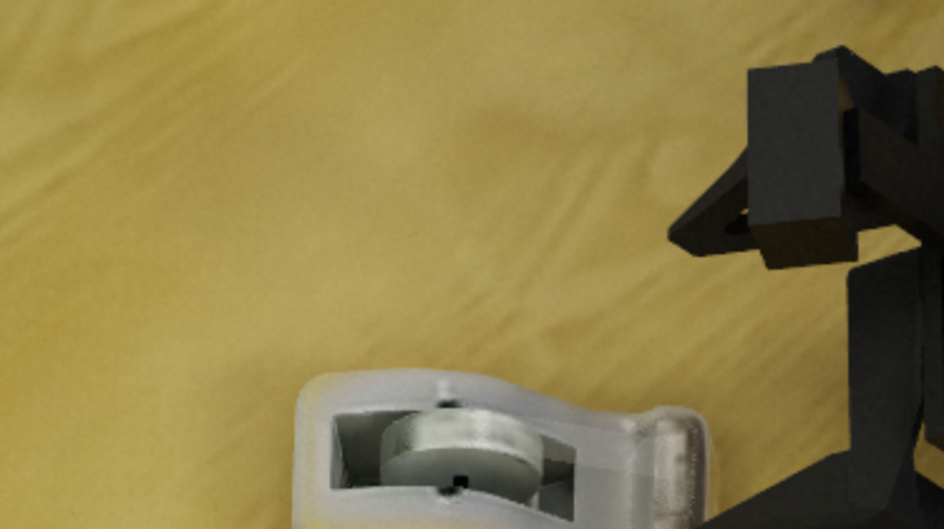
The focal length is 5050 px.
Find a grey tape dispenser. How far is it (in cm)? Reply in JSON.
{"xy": [368, 477], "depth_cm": 142.2}
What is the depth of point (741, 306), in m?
1.444
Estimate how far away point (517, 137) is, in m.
1.470
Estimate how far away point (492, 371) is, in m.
1.441
